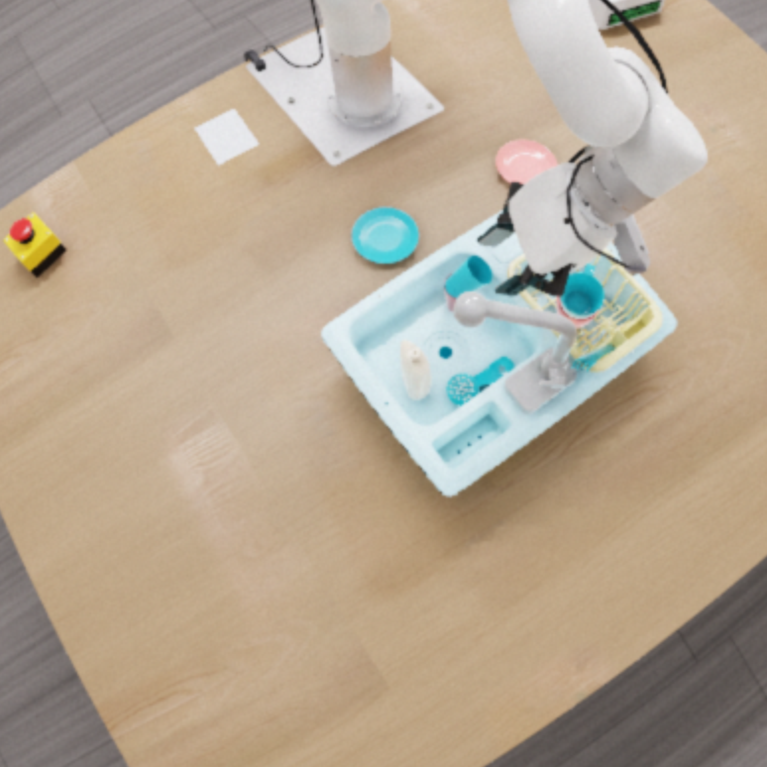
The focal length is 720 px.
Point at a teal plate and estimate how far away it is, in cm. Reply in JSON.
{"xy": [383, 242], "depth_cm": 102.9}
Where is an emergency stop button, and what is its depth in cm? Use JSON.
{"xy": [28, 240], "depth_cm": 102.6}
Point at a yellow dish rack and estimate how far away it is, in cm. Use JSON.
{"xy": [653, 314], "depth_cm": 85.8}
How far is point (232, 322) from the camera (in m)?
1.02
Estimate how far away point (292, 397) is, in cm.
98.9
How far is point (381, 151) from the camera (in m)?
1.07
